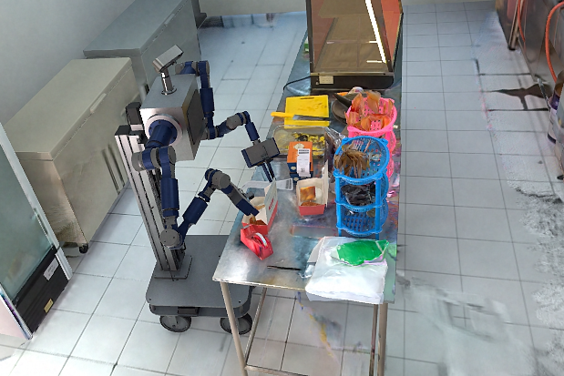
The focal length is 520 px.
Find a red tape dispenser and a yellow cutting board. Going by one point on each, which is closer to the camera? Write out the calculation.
Red tape dispenser: at (256, 245), depth ≈ 215.1 cm
Yellow cutting board: at (298, 105), depth ≈ 307.8 cm
Depths: 215.1 < 307.8
Answer: red tape dispenser
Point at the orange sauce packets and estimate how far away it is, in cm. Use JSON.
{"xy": [358, 102], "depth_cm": 235.1}
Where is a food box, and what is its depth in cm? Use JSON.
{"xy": [324, 185], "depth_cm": 234.6}
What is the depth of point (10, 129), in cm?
329.7
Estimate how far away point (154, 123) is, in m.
2.091
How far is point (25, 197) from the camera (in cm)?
294.6
